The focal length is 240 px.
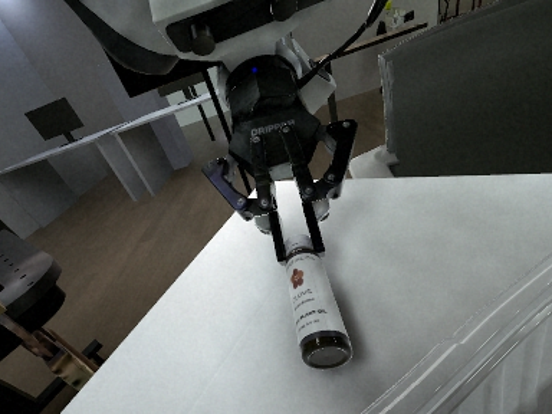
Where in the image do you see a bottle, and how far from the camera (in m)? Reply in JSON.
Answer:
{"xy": [308, 278], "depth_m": 0.138}

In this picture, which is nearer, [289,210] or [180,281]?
[180,281]

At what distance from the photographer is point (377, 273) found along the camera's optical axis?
0.550 feet

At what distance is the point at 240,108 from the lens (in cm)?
20.3

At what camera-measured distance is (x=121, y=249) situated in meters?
1.735

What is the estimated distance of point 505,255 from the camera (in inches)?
6.23

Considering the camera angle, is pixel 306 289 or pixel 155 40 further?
pixel 155 40

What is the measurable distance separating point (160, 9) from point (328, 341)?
0.735ft

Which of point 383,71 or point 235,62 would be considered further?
point 383,71

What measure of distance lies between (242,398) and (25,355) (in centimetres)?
174.8

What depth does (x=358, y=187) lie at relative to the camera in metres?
0.257

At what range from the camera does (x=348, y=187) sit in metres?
0.262

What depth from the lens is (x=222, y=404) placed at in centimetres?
12.4

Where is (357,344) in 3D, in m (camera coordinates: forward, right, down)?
(0.134, 0.043, 0.074)

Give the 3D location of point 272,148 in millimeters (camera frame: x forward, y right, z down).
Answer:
(201, -4, -49)

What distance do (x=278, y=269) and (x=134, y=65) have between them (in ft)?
0.852

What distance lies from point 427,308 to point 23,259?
15.51 inches

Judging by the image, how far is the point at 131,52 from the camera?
0.233 m
